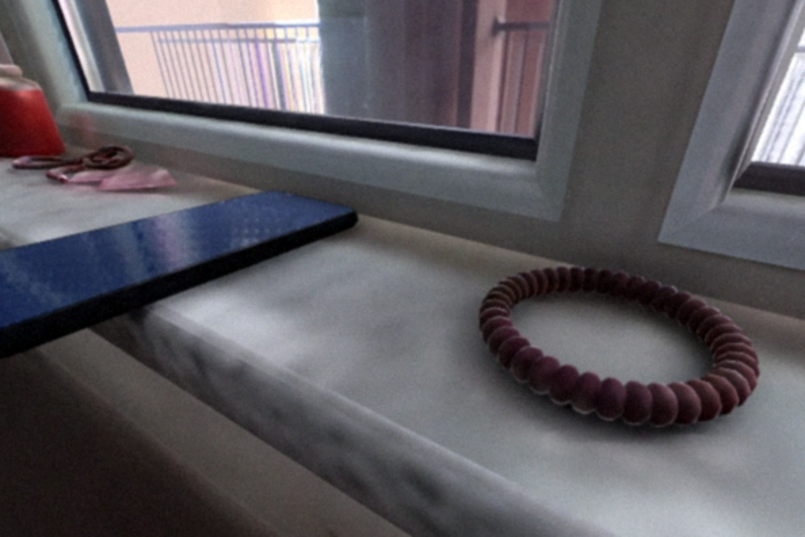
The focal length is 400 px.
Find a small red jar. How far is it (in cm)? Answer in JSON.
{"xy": [14, 126], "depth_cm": 33.8}
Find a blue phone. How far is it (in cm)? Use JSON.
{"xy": [226, 242], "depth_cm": 17.6}
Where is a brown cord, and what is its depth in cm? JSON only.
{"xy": [103, 159], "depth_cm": 30.9}
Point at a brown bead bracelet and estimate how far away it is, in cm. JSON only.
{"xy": [735, 361], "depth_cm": 11.0}
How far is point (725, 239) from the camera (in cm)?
15.7
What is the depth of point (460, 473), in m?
0.089
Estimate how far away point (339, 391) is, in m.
0.110
